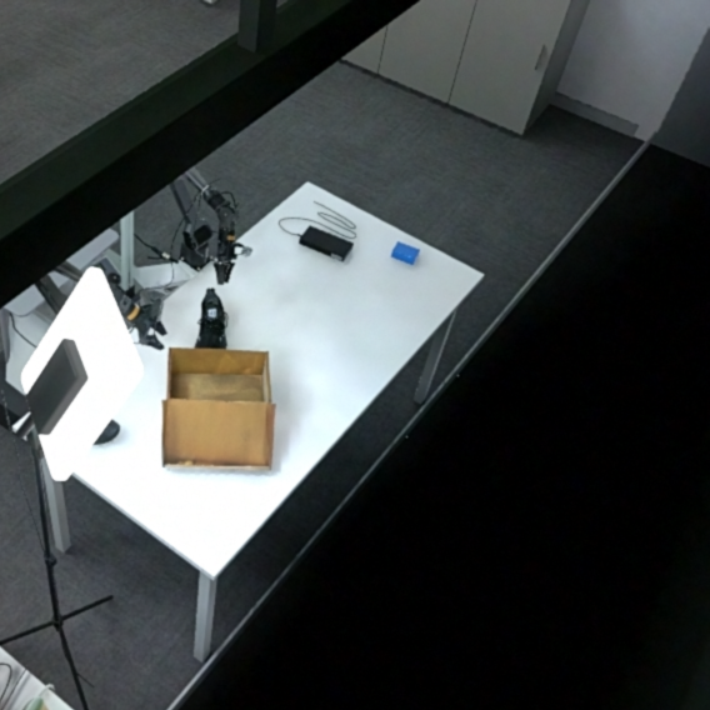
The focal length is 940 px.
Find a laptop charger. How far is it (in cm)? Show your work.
Location: (331, 245)
Opposite edges: (303, 233), (349, 253)
Size in the image = √((349 - 303)² + (253 - 233)²) = 50 px
True size ≈ 19.2 cm
Depth = focal length · true size / size in the image = 940 · 19.2 / 50 = 361.0 cm
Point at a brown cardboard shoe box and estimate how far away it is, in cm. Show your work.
Location: (228, 411)
Opposite edges: (162, 407), (274, 410)
Size in the image = √((274 - 162)² + (410 - 407)²) = 112 px
True size ≈ 34.2 cm
Depth = focal length · true size / size in the image = 940 · 34.2 / 112 = 287.0 cm
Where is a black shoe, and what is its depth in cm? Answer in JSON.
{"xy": [213, 305], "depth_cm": 324.1}
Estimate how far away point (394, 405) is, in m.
4.004
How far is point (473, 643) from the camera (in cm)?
333.2
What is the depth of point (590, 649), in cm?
154.1
